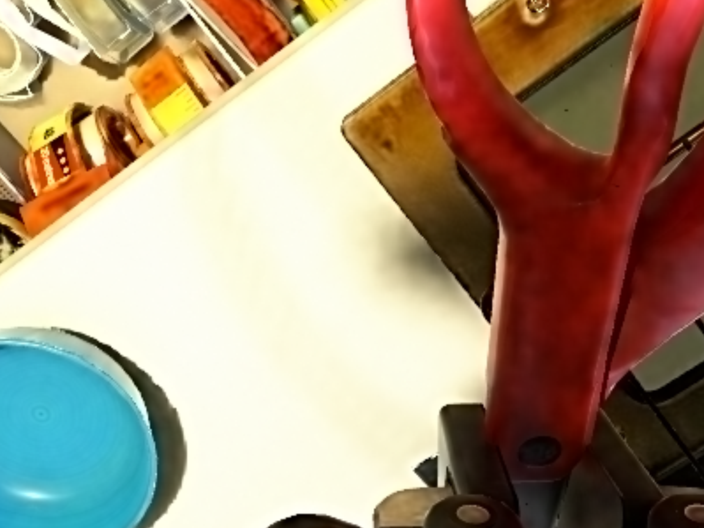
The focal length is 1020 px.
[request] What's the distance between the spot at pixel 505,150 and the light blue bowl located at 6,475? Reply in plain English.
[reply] Roughly 42.2 centimetres.
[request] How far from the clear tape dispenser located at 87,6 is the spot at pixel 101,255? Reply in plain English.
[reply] About 16.4 centimetres apart.
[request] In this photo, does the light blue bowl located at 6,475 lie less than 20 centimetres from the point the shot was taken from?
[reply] no
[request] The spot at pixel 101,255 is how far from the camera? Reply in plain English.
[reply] It's roughly 44.9 centimetres from the lens.
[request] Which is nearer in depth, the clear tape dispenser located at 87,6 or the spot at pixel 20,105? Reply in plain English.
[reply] That would be the clear tape dispenser located at 87,6.
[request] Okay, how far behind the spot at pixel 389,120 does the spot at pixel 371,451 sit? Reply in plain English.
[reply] It's 12.9 centimetres farther away.
